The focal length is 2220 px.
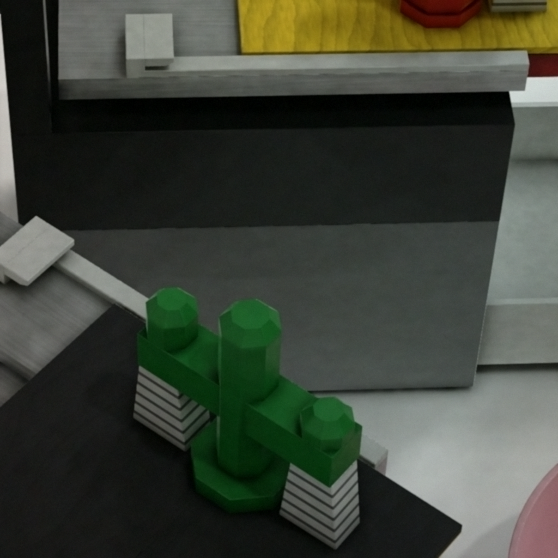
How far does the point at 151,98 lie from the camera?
771 millimetres

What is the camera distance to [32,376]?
668 mm

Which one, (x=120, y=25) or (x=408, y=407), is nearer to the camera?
(x=120, y=25)

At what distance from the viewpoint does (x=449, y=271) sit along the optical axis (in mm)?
826

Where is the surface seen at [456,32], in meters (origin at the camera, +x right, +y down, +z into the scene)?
(0.061, -0.085, 0.762)

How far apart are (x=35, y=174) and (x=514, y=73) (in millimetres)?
169

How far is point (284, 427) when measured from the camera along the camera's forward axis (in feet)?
1.960

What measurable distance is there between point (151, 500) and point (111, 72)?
0.588ft

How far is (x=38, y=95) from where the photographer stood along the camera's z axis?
74.4 cm

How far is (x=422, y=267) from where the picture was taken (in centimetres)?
82.3

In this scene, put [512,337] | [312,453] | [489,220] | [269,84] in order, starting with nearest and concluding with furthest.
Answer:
[312,453]
[269,84]
[489,220]
[512,337]

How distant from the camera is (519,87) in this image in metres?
0.763

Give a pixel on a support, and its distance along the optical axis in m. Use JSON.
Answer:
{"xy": [340, 503], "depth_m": 0.612}

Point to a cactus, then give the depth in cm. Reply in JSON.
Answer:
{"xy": [315, 429], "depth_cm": 58.9}

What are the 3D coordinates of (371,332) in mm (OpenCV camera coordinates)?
(36, 21, 851)

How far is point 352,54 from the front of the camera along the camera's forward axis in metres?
0.755

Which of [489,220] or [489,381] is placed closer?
[489,220]

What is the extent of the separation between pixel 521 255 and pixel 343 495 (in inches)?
12.69

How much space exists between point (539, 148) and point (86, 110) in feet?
0.825
